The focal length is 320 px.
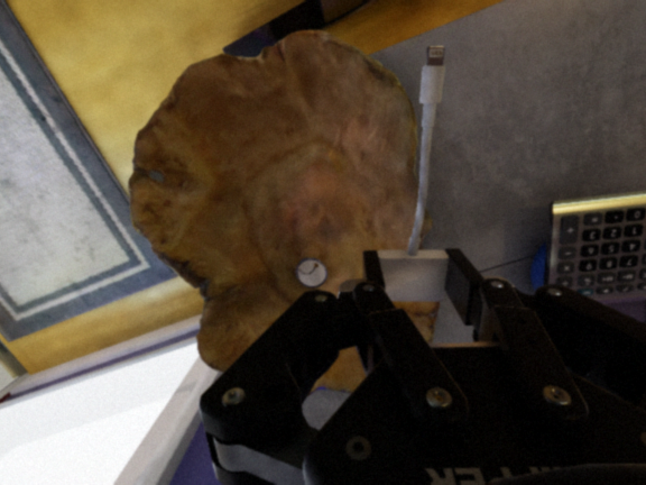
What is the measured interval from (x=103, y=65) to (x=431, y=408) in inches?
49.68

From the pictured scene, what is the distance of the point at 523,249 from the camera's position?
12.10 inches

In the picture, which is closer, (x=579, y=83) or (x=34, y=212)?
(x=579, y=83)

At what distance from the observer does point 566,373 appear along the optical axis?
7.2 centimetres

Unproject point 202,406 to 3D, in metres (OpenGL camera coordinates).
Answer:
(-0.028, -0.038, -0.078)

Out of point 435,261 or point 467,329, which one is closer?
point 435,261

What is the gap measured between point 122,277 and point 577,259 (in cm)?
134.0

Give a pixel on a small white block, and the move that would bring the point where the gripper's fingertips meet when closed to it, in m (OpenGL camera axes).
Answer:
(415, 281), offset (0.001, -0.007, 0.006)

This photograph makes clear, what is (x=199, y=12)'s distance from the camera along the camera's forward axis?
3.043ft

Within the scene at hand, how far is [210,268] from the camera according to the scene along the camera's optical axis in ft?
0.95

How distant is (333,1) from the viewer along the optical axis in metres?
0.69

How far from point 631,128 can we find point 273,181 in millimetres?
317

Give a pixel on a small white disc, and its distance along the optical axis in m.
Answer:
[314, 280], 0.317 m

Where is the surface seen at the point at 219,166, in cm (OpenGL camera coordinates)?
(-8.5, 6.3, -27.6)

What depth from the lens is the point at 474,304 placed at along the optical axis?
0.13 meters

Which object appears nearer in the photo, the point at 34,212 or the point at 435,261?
the point at 435,261

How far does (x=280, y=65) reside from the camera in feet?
0.76

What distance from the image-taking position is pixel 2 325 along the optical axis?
1328 millimetres

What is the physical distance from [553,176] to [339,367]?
26.9cm
